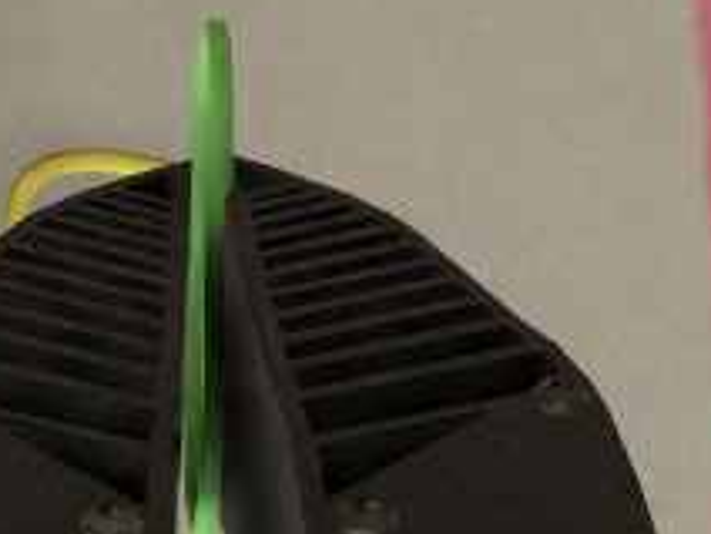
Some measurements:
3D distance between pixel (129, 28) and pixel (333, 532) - 0.14 m
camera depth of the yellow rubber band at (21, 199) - 0.25 m
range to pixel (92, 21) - 0.25 m
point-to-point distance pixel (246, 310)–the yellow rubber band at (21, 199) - 0.10 m
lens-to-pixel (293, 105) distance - 0.26 m
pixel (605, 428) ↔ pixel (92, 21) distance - 0.13 m
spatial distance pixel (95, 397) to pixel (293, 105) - 0.13 m
